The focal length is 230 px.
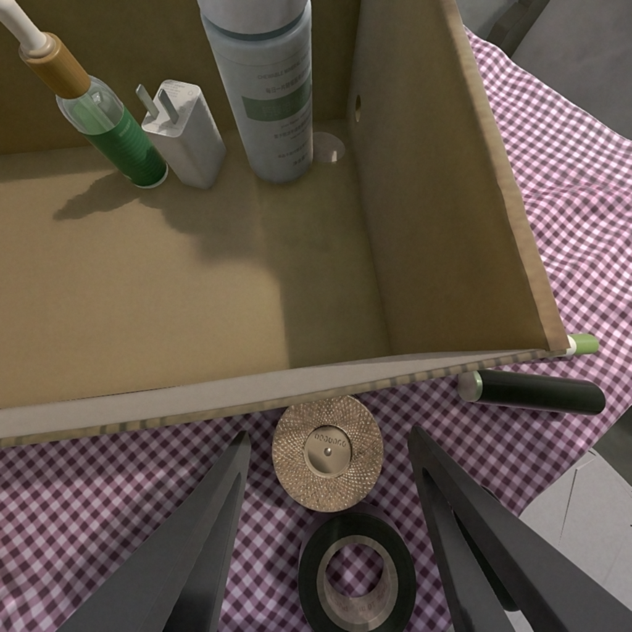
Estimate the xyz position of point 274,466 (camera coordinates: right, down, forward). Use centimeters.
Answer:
(-1.9, 7.1, 11.0)

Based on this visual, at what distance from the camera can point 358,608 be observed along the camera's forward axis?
0.418ft

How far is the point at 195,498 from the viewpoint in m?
0.070

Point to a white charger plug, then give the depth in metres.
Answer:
(179, 103), 0.143 metres

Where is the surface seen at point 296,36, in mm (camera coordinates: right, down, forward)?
(-9, -124, 104)

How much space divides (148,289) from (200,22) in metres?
0.161

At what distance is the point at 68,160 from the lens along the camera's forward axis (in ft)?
0.610

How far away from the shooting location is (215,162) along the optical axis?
0.175 metres

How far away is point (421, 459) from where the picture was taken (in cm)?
9.4

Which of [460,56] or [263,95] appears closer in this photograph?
[460,56]

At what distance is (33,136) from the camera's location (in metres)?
0.177

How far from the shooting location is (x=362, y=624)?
120mm

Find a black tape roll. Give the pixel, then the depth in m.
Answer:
(392, 595), 0.122 m

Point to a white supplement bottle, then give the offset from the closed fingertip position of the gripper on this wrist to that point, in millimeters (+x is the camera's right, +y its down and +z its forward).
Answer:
(278, 147), offset (-30, -162, 42)

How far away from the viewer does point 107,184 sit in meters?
0.182

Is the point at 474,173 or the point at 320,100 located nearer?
the point at 474,173

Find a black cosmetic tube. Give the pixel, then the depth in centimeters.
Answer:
(486, 392), 13.5 centimeters

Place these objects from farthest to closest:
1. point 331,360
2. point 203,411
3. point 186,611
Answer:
1. point 331,360
2. point 186,611
3. point 203,411

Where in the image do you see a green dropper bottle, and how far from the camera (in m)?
(105, 111), 0.131 m

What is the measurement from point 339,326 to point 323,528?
0.115 meters

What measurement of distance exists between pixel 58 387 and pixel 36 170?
0.567ft

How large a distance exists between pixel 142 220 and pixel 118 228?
0.018m
